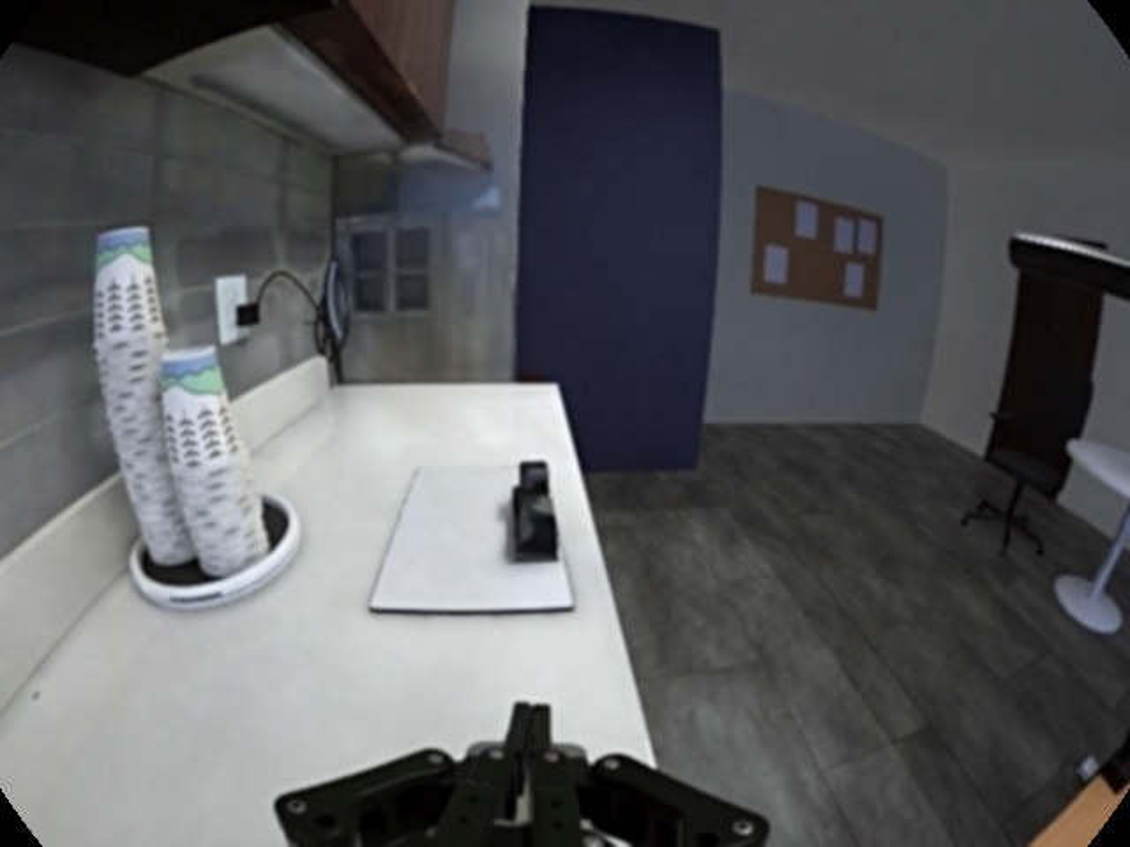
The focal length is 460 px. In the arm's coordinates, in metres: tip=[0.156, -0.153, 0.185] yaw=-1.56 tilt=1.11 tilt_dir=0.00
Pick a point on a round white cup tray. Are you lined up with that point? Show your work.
Round white cup tray: pixel (182, 583)
Going straight down, the gripper lands at: (537, 832)
Gap right in the picture: about -0.392 m
Gap up in the picture: about 0.167 m
Picture right, in the arm's axes = (cos(yaw), sin(yaw)) = (cos(-1.56), sin(-1.56)) = (0.011, -1.000)
Picture up, in the arm's axes = (-sin(yaw), cos(yaw)) = (1.000, 0.011)
Move = gap right * picture right + gap up * picture up = -0.392 * (0.011, -1.000) + 0.167 * (1.000, 0.011) = (0.163, 0.394) m
Target = tip + move = (0.156, -0.153) + (0.163, 0.394) = (0.319, 0.241) m
Length of the move = sqrt(0.163^2 + 0.394^2) = 0.426 m
Lined up (within 0.02 m)? 0.426 >= 0.02, so no
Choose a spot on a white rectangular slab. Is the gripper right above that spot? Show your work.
White rectangular slab: pixel (445, 528)
Going straight down, the gripper lands at: (537, 832)
Gap right in the picture: about -0.126 m
Gap up in the picture: about 0.350 m
Picture right, in the arm's axes = (cos(yaw), sin(yaw)) = (cos(-1.56), sin(-1.56)) = (0.011, -1.000)
Picture up, in the arm's axes = (-sin(yaw), cos(yaw)) = (1.000, 0.011)
Move = gap right * picture right + gap up * picture up = -0.126 * (0.011, -1.000) + 0.350 * (1.000, 0.011) = (0.349, 0.130) m
Target = tip + move = (0.156, -0.153) + (0.349, 0.130) = (0.505, -0.023) m
Length of the move = sqrt(0.349^2 + 0.130^2) = 0.372 m
Lined up (within 0.02 m)? 0.372 >= 0.02, so no
